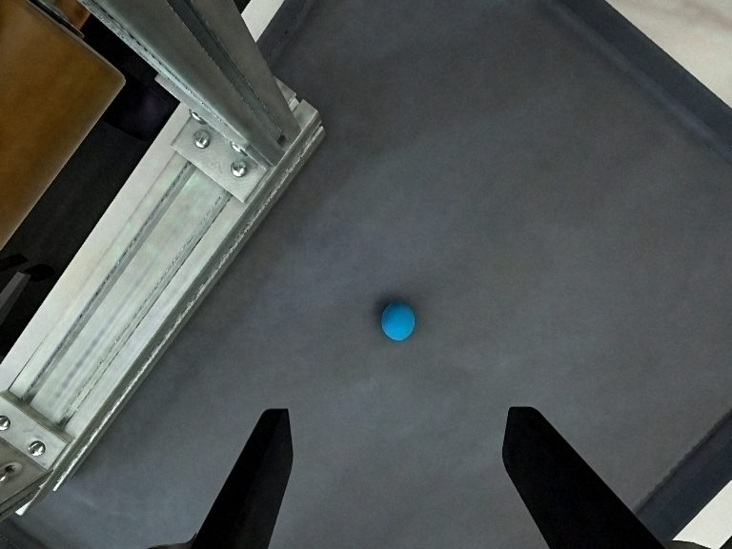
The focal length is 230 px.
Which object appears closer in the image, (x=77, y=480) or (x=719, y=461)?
(x=719, y=461)

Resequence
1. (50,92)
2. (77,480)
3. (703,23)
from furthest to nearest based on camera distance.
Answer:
1. (77,480)
2. (703,23)
3. (50,92)

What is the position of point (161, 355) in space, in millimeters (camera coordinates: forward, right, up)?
(241, -218, -86)

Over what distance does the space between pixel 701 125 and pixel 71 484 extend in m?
0.763

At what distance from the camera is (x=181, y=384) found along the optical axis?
245 mm

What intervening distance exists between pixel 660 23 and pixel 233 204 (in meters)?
0.447

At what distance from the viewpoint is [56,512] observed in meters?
0.262

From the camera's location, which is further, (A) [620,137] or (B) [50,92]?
(A) [620,137]

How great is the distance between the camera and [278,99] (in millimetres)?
150

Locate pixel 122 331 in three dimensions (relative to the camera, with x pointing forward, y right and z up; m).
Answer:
(0.205, -0.221, -0.051)

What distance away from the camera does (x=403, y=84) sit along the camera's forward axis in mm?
224

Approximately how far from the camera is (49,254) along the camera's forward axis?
3.107 feet

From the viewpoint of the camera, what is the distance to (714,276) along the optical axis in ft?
0.763

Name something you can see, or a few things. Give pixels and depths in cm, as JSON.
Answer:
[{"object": "metal stand", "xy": [48, 421], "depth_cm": 20.9}, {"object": "blue ball", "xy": [402, 320], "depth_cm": 21.0}]

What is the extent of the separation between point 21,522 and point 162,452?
195mm

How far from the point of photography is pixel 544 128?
22.5 cm

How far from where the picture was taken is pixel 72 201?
36.71 inches

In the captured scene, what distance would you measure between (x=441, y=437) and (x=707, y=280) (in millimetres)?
320
